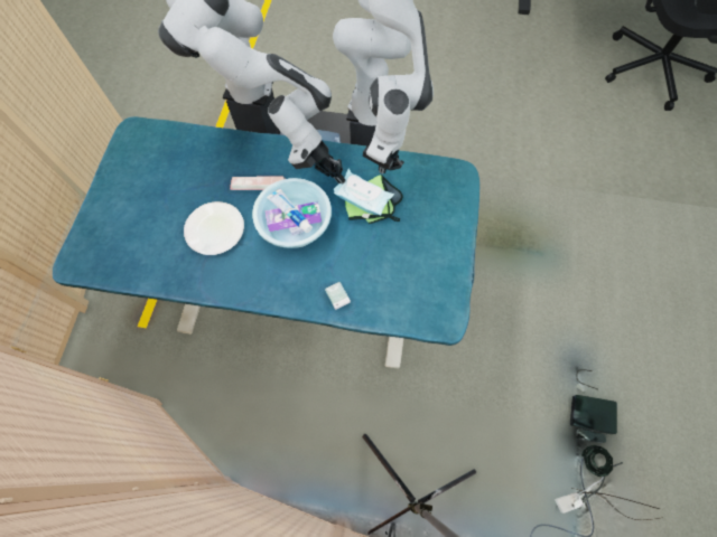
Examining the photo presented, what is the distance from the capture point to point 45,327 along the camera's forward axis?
2044 mm

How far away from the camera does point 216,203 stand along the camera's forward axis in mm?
1648

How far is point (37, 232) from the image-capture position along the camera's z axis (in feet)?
6.44

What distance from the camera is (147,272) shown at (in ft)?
5.15

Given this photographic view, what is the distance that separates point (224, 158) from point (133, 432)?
98.8cm

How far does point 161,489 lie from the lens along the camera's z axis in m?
1.28

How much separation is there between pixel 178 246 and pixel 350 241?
0.58 meters

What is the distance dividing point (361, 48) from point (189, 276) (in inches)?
36.33

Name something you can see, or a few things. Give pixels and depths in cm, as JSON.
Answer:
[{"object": "thin black pole", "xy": [431, 519], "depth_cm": 127.7}, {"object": "white round plate", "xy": [211, 218], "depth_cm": 164.1}, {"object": "green towel", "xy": [381, 180], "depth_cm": 167.4}]

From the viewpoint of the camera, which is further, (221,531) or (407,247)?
(407,247)

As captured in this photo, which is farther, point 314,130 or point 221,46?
point 314,130

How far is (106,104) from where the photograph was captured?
94.25 inches

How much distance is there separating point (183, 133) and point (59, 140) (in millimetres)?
721

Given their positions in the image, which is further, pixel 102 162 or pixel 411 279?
pixel 102 162

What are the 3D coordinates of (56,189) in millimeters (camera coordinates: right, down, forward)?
(-1334, -349, 2083)

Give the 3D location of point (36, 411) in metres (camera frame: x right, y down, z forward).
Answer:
(-0.736, 0.326, 1.077)

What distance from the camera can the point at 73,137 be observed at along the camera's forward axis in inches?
85.55

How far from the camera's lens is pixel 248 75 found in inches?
52.14
